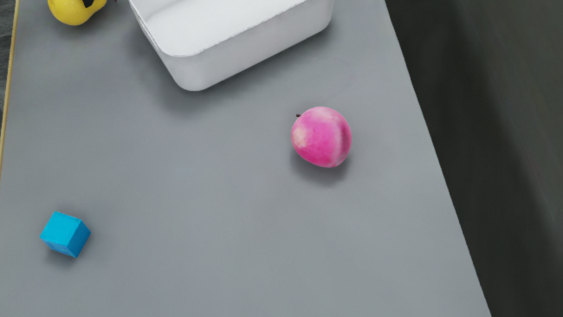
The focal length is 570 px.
> Give your best guess for how wide the pink peach is. Tell me briefly.
roughly 3.0 inches
> I'm about to grab the blue cube. How wide is it? Tell me briefly.
Approximately 2.2 inches.
> Estimate depth: the blue cube. Tell me briefly.
Maybe 27.9 inches.
> Depth of the pink peach from the viewer? Tell me briefly.
It's roughly 27.7 inches from the lens.
